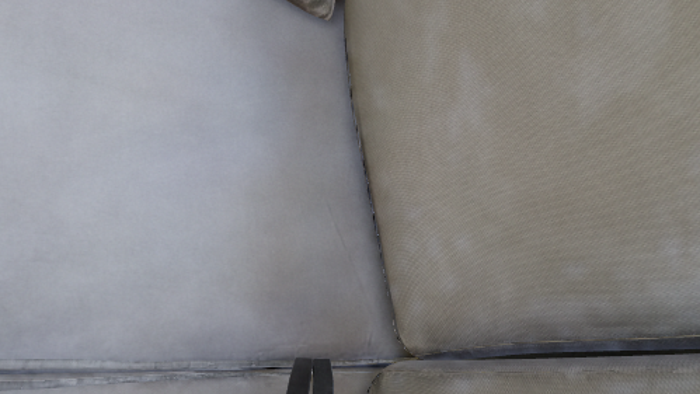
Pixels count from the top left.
What's the camera's distance to pixel (61,292) in cm?
=> 26.1 cm
What's the camera depth reading for pixel (342,17) in cm?
=> 62.9 cm
Work out how much farther pixel (17,69) lies from the camera than pixel (11,268) does. I need it in cm.
=> 5.1 cm
